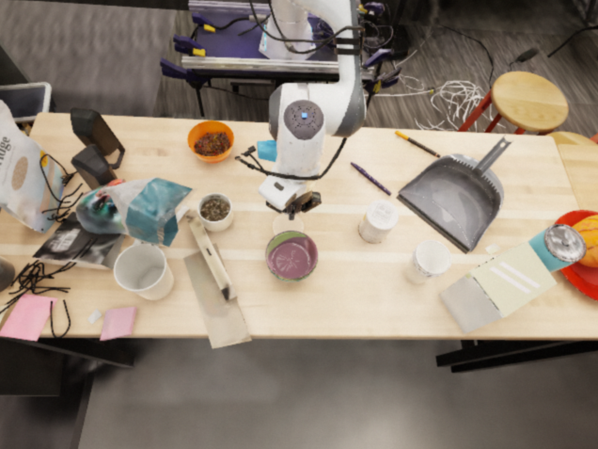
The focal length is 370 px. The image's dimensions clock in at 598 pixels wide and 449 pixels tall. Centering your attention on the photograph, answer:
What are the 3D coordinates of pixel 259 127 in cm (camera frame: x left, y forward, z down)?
(11.4, 106.0, -27.7)

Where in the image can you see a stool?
(524, 96)

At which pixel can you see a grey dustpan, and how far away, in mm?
[463, 214], 976 mm

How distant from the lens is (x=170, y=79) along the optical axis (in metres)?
2.41

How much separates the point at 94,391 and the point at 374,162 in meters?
1.53

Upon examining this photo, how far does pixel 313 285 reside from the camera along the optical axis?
87.2 centimetres

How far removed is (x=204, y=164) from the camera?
3.257ft

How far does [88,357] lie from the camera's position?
127.1 cm

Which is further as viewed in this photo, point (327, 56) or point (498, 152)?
point (327, 56)

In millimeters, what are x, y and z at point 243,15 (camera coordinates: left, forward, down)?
(194, 1288, -725)

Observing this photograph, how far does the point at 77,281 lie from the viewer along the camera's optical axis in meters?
0.83

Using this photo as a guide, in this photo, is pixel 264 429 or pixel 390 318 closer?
pixel 390 318

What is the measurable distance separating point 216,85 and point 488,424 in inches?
93.89

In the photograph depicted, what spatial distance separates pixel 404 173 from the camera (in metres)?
1.03

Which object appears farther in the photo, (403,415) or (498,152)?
(403,415)

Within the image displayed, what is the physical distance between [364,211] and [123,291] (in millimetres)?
609

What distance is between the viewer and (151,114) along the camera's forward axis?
227.8 centimetres

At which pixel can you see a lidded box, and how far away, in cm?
(503, 294), 72.9 cm

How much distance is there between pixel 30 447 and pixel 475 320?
1.77 m

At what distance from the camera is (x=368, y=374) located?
1.71 metres

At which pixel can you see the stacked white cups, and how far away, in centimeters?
(421,263), 88.9 centimeters

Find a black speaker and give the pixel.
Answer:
(90, 120)
